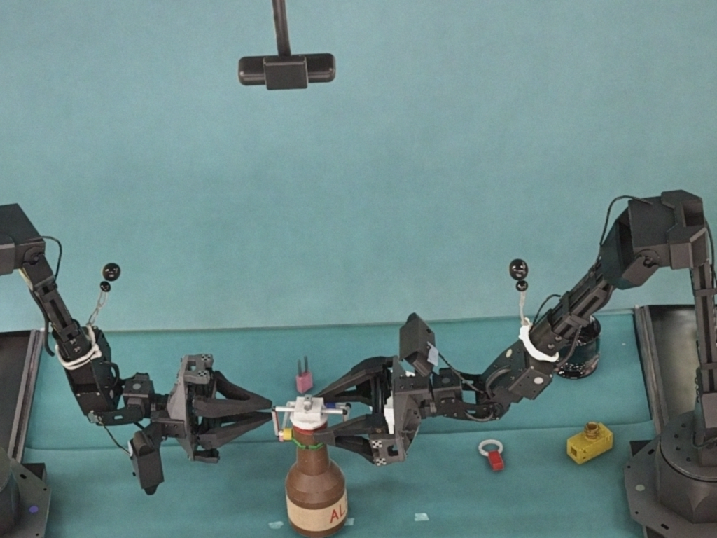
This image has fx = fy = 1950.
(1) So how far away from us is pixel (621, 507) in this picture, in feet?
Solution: 8.2 feet
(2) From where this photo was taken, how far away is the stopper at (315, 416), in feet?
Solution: 7.8 feet
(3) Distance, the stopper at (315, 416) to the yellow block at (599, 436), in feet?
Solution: 1.3 feet
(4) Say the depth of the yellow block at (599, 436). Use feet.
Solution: 8.4 feet
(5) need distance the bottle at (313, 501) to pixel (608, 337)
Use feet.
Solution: 1.8 feet
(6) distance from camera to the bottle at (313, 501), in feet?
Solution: 8.0 feet
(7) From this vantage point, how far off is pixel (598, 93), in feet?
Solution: 8.4 feet
